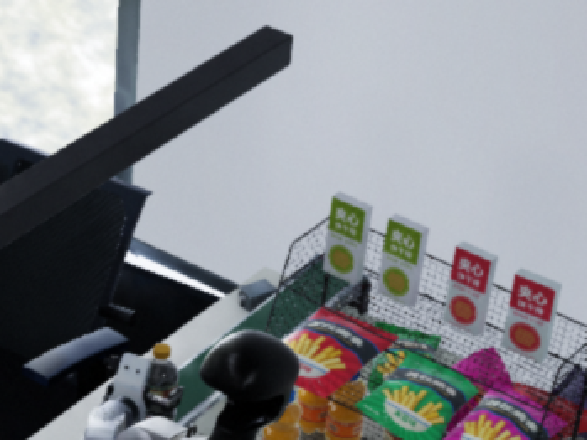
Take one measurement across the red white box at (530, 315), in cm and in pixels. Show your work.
Actual span ≈ 7.4 cm
Edge pixels: (508, 311), (554, 321)
Apparent span = sqrt((554 - 508)^2 + (321 - 311)^2) = 47 px
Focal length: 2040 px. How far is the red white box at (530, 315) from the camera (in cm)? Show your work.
Depth = focal length * actual span / apparent span = 2040 * 7.4 / 47 = 321.2 cm
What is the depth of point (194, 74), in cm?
225.6
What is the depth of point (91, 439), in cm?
313.7
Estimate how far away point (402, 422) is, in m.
3.184
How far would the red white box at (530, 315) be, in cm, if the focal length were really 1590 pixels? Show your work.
Depth = focal length * actual span / apparent span = 1590 * 7.4 / 47 = 250.3 cm
